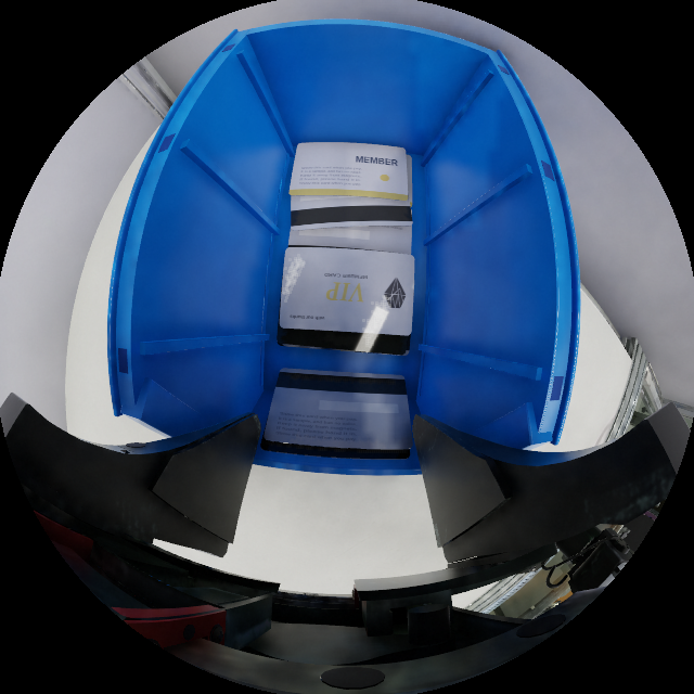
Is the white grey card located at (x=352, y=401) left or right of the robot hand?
Right.
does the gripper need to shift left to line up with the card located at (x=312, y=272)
Yes.
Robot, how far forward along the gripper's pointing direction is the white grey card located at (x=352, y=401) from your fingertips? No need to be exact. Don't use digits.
Two centimetres.
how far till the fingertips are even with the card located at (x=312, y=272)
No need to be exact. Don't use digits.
Seven centimetres.
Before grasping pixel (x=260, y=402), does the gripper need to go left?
Yes.
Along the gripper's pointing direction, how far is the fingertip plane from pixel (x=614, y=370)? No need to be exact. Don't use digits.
Four centimetres.
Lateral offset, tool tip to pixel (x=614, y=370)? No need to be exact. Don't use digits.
Thirty-four centimetres to the right.
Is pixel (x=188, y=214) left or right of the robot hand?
Left.
